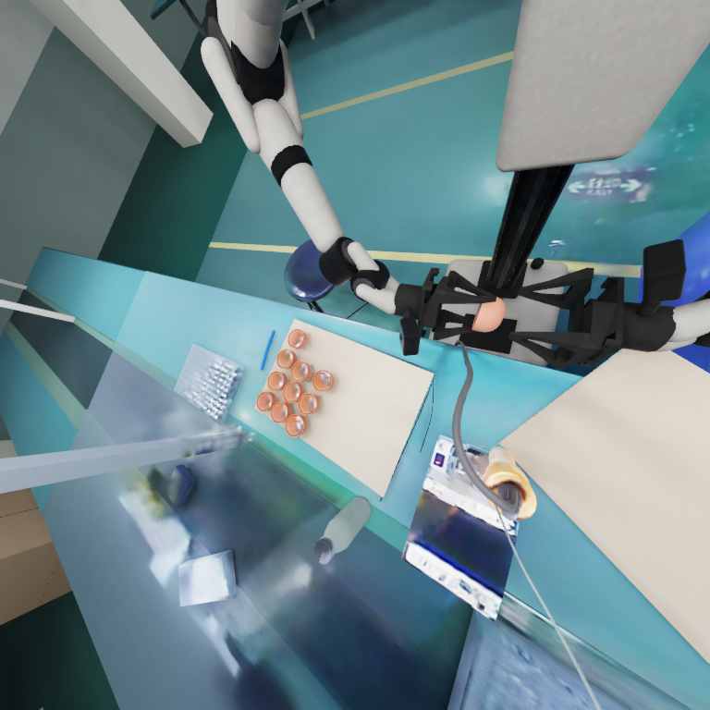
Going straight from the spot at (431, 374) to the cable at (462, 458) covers 12.9 inches.
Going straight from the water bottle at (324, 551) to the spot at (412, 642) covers 11.5 inches.
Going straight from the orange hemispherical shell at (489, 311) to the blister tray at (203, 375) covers 34.6 inches.
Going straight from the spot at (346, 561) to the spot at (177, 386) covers 31.8 inches.
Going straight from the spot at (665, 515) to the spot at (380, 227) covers 65.9 inches.
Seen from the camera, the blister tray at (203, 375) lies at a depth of 31.0 inches.
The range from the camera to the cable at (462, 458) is 7.0 inches.
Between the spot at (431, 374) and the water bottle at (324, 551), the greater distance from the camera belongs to the spot at (431, 374).
